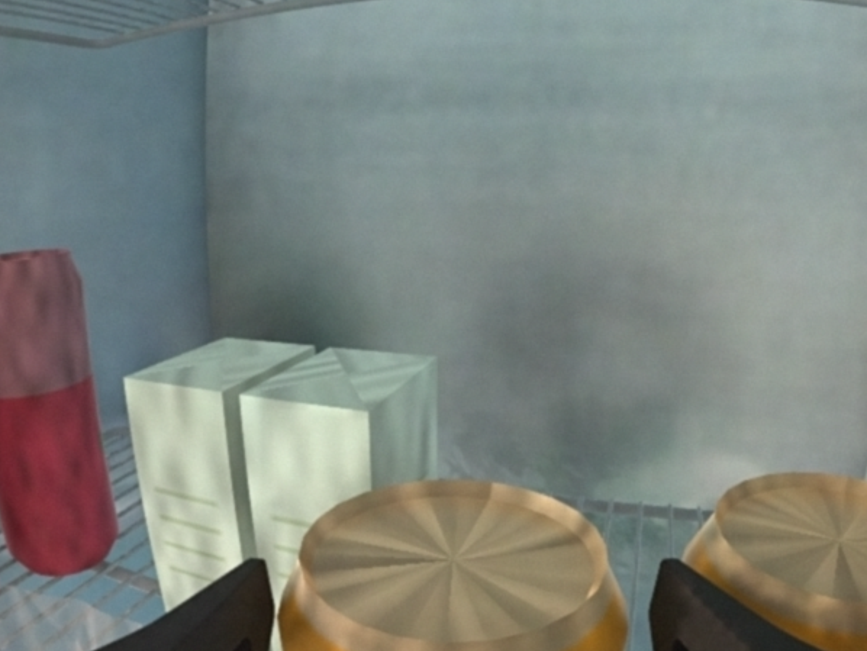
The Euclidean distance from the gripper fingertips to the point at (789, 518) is 3 inches.
